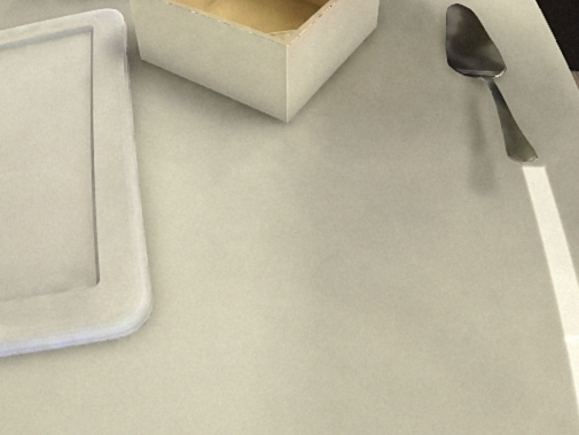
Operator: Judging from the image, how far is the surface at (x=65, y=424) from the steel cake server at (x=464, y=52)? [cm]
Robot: 37.0
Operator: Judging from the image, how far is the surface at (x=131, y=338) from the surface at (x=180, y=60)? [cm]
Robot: 20.1
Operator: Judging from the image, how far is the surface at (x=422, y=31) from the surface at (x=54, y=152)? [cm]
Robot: 29.1
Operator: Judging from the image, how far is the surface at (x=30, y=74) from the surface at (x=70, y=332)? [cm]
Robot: 22.2
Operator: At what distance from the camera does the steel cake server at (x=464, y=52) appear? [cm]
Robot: 43.0
